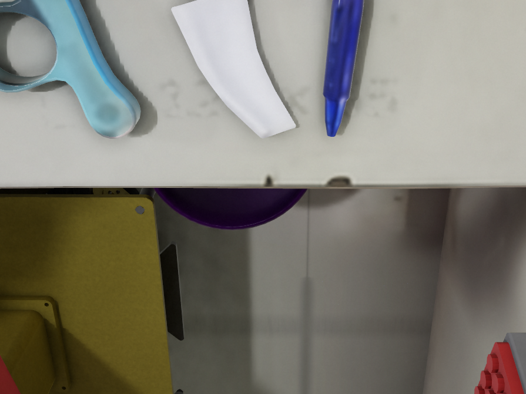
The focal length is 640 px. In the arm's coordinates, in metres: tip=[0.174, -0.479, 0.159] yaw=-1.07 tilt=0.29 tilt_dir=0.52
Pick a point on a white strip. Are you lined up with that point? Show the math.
White strip: at (231, 33)
Going straight down, the gripper lands at: (267, 84)
Error right in the picture ≈ -0.014 m
Error up in the picture ≈ 0.022 m
Picture right, in the arm's axes = (cos(yaw), sin(yaw)) = (cos(-1.07), sin(-1.07)) = (0.480, -0.877)
Picture up, in the arm's axes = (-sin(yaw), cos(yaw)) = (0.877, 0.480)
Move = error right × picture right + error up × picture up = -0.014 × (0.480, -0.877) + 0.022 × (0.877, 0.480) = (0.013, 0.023) m
New position = tip + move = (0.174, -0.479) + (0.013, 0.023) = (0.187, -0.456) m
Length of the move = √(0.013² + 0.023²) = 0.026 m
Lined up (within 0.02 m)? 0.026 ≥ 0.02, so no
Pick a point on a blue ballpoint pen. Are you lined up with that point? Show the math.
Blue ballpoint pen: at (339, 87)
Going straight down, the gripper lands at: (267, 84)
Error right in the picture ≈ 0.030 m
Error up in the picture ≈ 0.001 m
Picture right, in the arm's axes = (cos(yaw), sin(yaw)) = (cos(-1.07), sin(-1.07)) = (0.480, -0.877)
Picture up, in the arm's axes = (-sin(yaw), cos(yaw)) = (0.877, 0.480)
Move = error right × picture right + error up × picture up = 0.030 × (0.480, -0.877) + 0.001 × (0.877, 0.480) = (0.015, -0.026) m
New position = tip + move = (0.174, -0.479) + (0.015, -0.026) = (0.189, -0.505) m
Length of the move = √(0.015² + (-0.026)²) = 0.030 m
Lined up (within 0.02 m)? 0.030 ≥ 0.02, so no
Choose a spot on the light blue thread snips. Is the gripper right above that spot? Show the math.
Light blue thread snips: at (96, 82)
Going straight down, the gripper lands at: (267, 84)
Error right in the picture ≈ -0.070 m
Error up in the picture ≈ 0.004 m
Picture right, in the arm's axes = (cos(yaw), sin(yaw)) = (cos(-1.07), sin(-1.07)) = (0.480, -0.877)
Picture up, in the arm's axes = (-sin(yaw), cos(yaw)) = (0.877, 0.480)
Move = error right × picture right + error up × picture up = -0.070 × (0.480, -0.877) + 0.004 × (0.877, 0.480) = (-0.030, 0.063) m
New position = tip + move = (0.174, -0.479) + (-0.030, 0.063) = (0.144, -0.416) m
Length of the move = √((-0.030)² + 0.063²) = 0.070 m
Lined up (within 0.02 m)? 0.070 ≥ 0.02, so no
